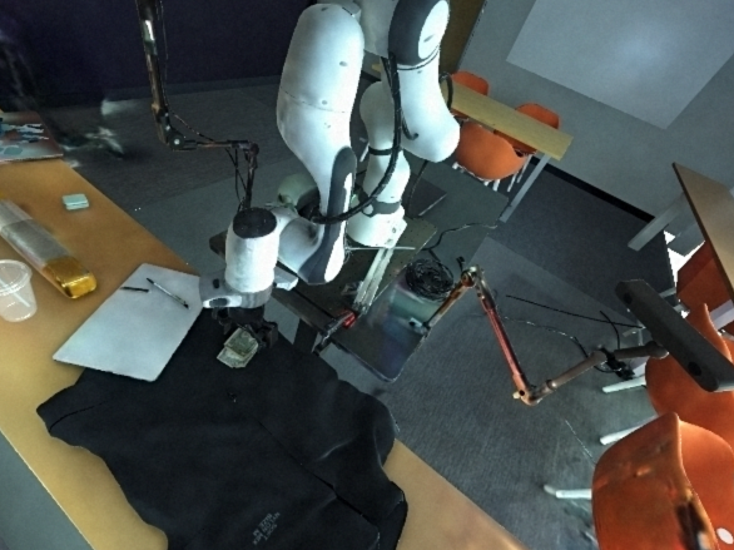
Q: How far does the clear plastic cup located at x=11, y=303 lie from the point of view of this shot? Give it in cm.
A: 64.2
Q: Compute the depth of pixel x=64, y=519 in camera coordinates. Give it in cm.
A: 102.0
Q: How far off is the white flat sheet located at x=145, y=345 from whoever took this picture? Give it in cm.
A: 71.6
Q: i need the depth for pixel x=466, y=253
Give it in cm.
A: 120.4
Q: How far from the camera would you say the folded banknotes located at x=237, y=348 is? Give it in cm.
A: 76.9
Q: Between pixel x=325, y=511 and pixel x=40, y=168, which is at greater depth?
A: pixel x=40, y=168
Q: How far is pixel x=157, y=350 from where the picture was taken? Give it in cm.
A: 71.5
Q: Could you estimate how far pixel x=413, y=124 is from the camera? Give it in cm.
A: 71.5
